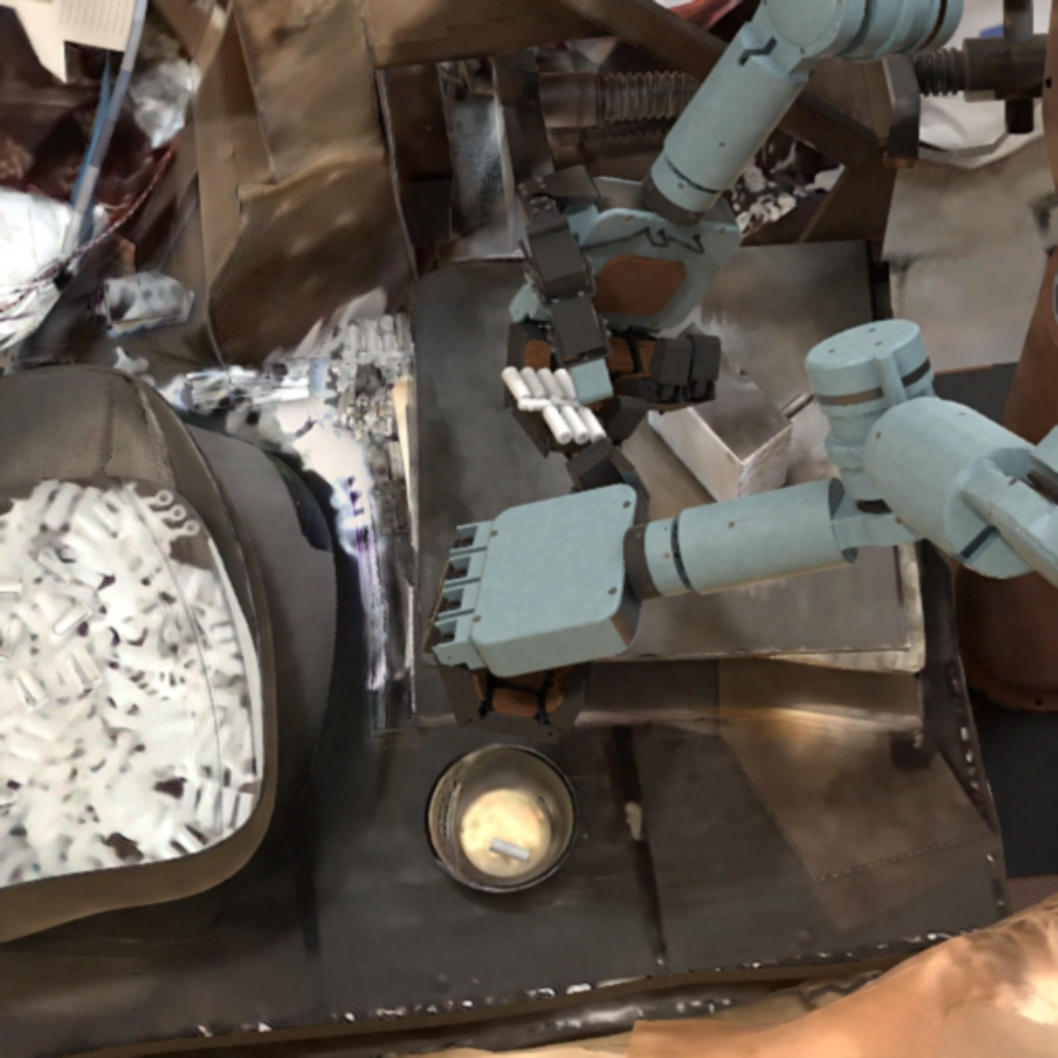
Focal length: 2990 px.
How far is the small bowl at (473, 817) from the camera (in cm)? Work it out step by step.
Physical size ≈ 10.1 cm
Edge pixels: (446, 872), (553, 765)
Apparent size = √((553 − 446)² + (872 − 765)²) = 151 px
Depth = focal length × physical size ÷ apparent size = 2990 × 10.1 ÷ 151 = 200.0 cm
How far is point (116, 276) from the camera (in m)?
2.135
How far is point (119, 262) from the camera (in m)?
2.137
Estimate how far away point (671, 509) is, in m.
1.977
